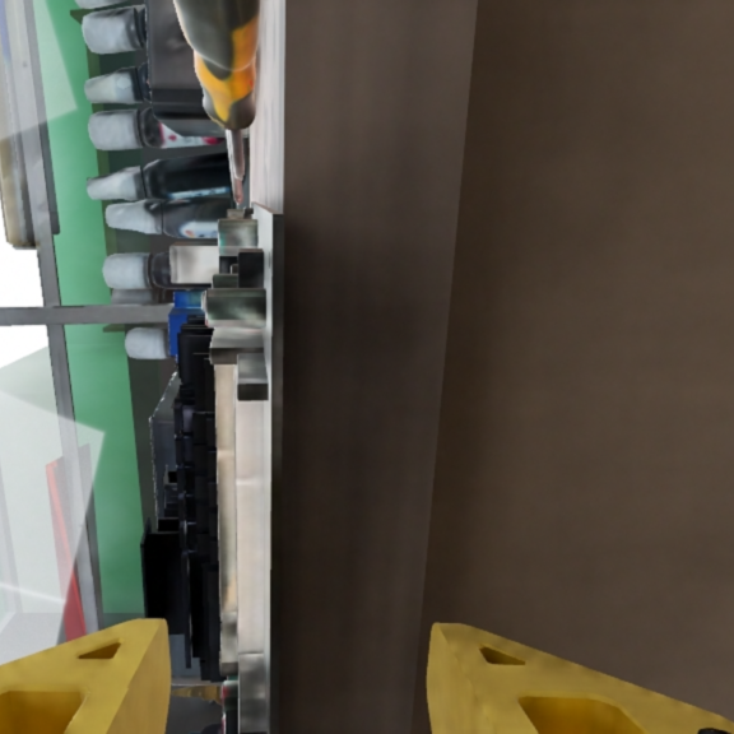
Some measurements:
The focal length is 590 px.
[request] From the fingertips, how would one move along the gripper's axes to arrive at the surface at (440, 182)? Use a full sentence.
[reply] Measured from the fingertips in the gripper frame, the surface at (440, 182) lies 0.9 inches to the right, 2.5 inches up and 1.5 inches forward.
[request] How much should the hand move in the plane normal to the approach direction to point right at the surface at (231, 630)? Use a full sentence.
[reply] The alignment correction needed for the surface at (231, 630) in the end effector's frame is 0.6 inches to the left and 1.4 inches down.
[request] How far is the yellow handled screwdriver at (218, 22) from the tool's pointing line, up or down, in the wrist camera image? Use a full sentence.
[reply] Measured in the wrist cam image, the yellow handled screwdriver at (218, 22)'s vertical distance from the end effector's aim line is 4.2 inches up.
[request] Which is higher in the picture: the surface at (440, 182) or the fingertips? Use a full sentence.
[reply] The surface at (440, 182) is higher in the picture.
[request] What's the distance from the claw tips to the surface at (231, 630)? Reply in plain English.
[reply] Straight-line range from the fingertips to the surface at (231, 630): 2.1 inches.
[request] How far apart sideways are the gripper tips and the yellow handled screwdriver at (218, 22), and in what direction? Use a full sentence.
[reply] The side offset from the fingertips to the yellow handled screwdriver at (218, 22) works out to 1.0 inches to the left.
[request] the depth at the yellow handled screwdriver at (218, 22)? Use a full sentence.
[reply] From the look of it, the yellow handled screwdriver at (218, 22) is 7.4 inches from the camera.
